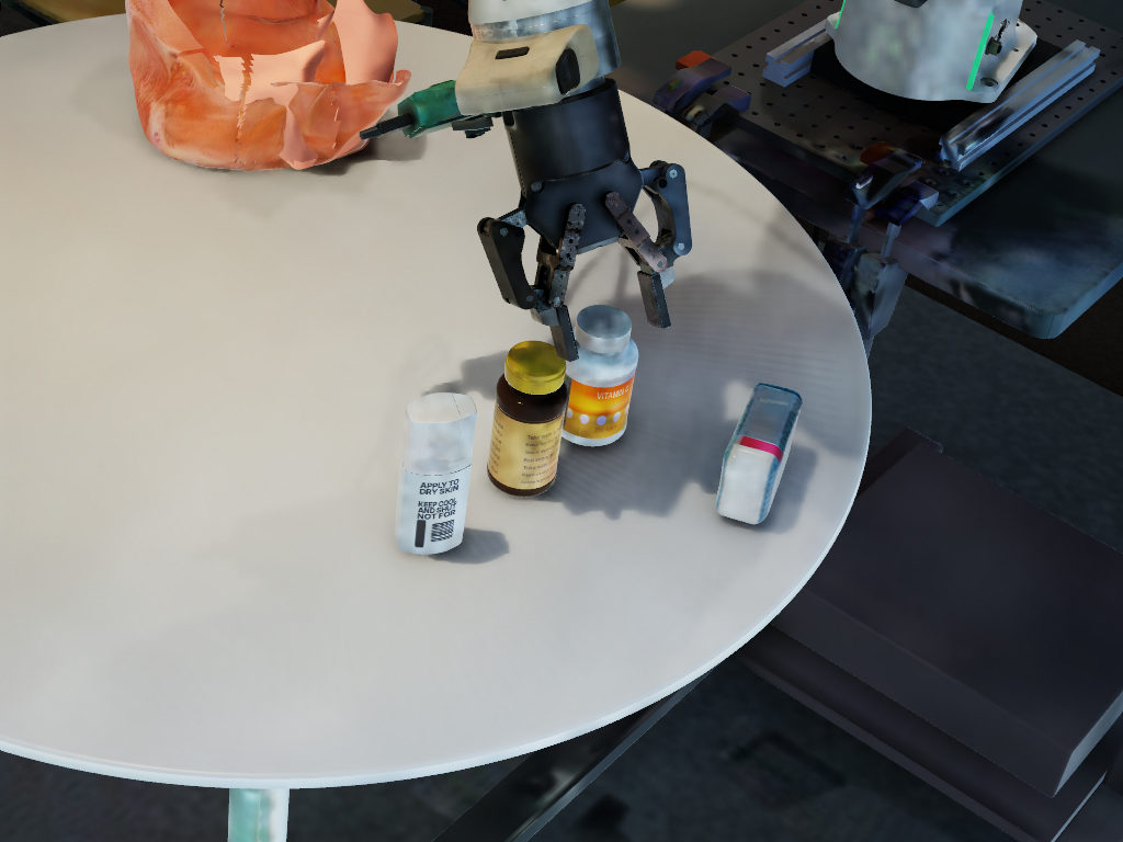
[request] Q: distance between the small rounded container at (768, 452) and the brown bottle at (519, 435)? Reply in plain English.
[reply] Estimated: 0.6 ft.
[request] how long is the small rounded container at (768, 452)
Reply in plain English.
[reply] It comes to about 0.3 ft.
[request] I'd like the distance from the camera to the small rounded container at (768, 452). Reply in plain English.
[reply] Its depth is about 4.5 ft.
